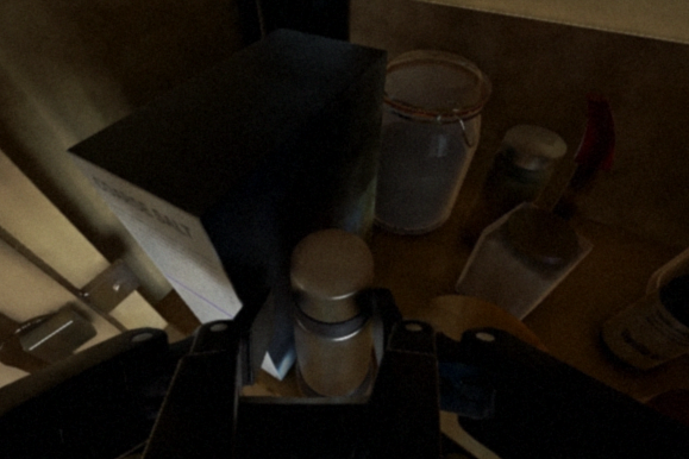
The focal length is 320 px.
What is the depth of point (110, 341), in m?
0.08
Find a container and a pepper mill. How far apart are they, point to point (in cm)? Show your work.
Container: at (678, 329), depth ~ 18.5 cm
Pepper mill: at (315, 270), depth ~ 11.3 cm
Gap in the image plane ~ 20.8 cm
Depth gap = 18.5 - 11.3 = 7.2 cm
Distance = sqrt(gap in the image plane**2 + depth gap**2) = sqrt(20.8**2 + 7.2**2) = 22.0 cm
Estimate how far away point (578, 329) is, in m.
0.25
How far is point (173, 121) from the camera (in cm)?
13.0
